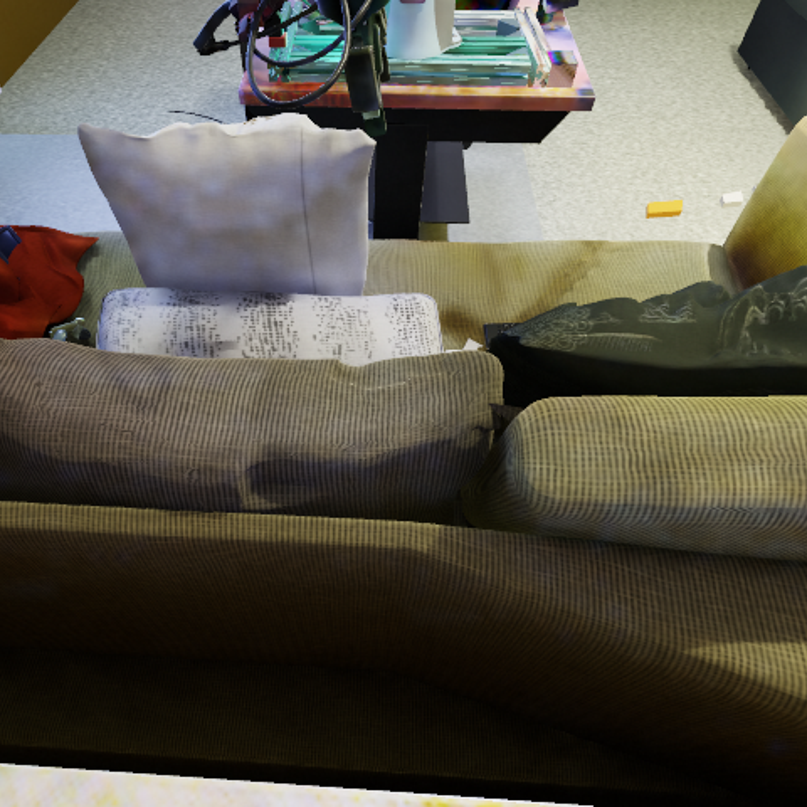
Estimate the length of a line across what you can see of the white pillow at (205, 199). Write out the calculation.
Real size ≈ 38.6 cm
Endpoints: (104, 195), (367, 207)
Size in the image = sqrt((367 - 104)^2 + (207 - 195)^2) = 263 px
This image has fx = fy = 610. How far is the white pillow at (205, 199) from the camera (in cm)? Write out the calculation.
Depth = focal length * real size / size in the image = 610 * 38.6 / 263 = 89.5 cm
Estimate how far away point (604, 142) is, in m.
2.30
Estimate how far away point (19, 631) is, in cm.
84.2
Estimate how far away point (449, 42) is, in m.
1.10
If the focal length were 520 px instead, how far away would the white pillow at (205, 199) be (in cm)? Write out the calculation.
Depth = focal length * real size / size in the image = 520 * 38.6 / 263 = 76.3 cm
